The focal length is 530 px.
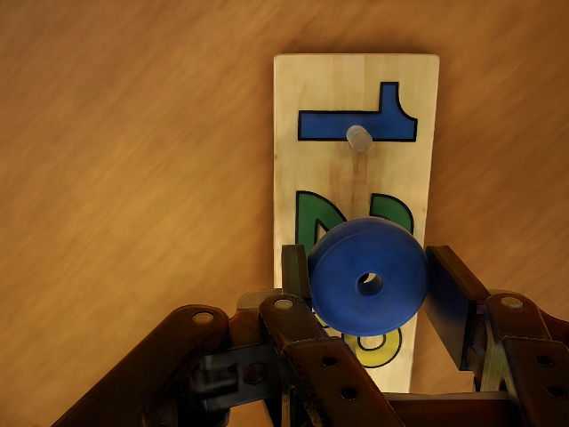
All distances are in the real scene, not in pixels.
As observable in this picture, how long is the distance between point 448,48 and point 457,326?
3.76 inches

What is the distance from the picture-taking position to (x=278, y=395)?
0.13 m

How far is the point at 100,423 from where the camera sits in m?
0.08

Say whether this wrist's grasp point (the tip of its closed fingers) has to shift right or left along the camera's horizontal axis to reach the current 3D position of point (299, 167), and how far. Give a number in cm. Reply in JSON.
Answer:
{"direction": "left", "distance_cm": 2.0}

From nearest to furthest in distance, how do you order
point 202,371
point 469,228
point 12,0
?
1. point 202,371
2. point 12,0
3. point 469,228

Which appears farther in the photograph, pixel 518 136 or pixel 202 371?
pixel 518 136

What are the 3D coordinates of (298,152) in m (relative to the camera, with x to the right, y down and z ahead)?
(0.005, -0.021, 0.178)

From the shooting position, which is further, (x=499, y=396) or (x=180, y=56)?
(x=180, y=56)

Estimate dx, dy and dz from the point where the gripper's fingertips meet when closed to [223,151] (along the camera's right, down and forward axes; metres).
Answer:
(-0.047, -0.041, 0.019)

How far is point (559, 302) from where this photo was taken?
21.1cm

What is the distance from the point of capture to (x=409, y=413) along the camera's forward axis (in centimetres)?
9.1

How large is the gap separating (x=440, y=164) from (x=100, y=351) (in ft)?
0.50

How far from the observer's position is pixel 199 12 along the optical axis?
0.17 m

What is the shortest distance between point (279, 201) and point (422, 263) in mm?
54

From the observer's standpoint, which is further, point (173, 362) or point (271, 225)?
point (271, 225)

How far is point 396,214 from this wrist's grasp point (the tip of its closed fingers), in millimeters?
28

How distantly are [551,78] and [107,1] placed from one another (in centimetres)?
15.3

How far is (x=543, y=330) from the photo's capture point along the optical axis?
11.2 centimetres

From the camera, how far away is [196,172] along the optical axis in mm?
192

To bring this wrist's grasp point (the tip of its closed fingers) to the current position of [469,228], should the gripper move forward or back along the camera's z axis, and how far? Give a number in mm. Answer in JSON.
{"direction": "forward", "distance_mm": 30}

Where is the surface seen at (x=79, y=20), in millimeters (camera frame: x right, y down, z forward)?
(-68, -64, 175)

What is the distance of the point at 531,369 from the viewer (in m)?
0.09

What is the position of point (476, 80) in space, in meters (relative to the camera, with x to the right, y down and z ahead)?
(0.066, -0.046, 0.183)

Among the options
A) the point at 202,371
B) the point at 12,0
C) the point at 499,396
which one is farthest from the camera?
the point at 12,0

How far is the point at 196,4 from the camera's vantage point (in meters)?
0.17

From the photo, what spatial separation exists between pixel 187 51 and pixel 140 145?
3.7 centimetres

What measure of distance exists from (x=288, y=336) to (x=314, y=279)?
50mm
